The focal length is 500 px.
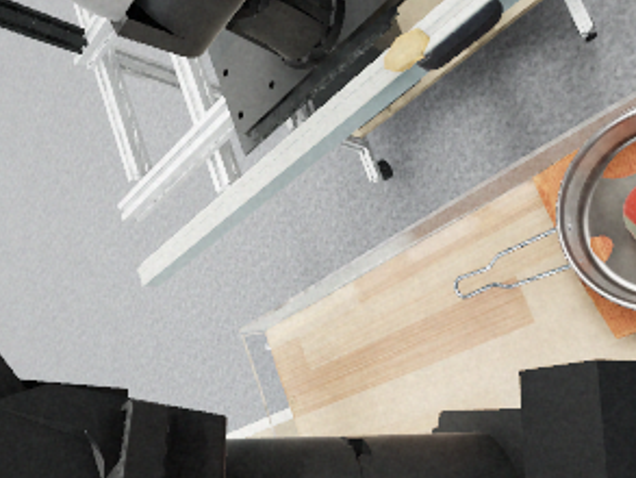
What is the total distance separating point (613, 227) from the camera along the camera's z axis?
0.246m

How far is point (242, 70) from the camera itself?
17.34 inches

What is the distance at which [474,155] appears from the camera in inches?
37.27

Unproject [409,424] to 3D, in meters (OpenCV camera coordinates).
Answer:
(0.068, 0.134, 0.332)

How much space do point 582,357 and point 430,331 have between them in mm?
101

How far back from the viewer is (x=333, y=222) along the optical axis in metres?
1.175

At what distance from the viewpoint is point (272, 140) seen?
1320 millimetres

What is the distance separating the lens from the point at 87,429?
0.322 ft

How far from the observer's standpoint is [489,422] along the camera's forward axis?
0.167 meters

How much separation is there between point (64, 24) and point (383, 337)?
0.493m

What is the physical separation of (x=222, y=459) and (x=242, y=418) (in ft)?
4.395

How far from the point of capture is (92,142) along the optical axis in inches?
74.87

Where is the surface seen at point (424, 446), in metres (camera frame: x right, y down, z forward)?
(0.037, 0.070, 0.153)

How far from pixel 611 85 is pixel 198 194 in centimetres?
108.3

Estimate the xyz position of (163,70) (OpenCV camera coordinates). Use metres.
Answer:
(-0.181, -0.203, 0.725)

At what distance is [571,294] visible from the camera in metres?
0.264
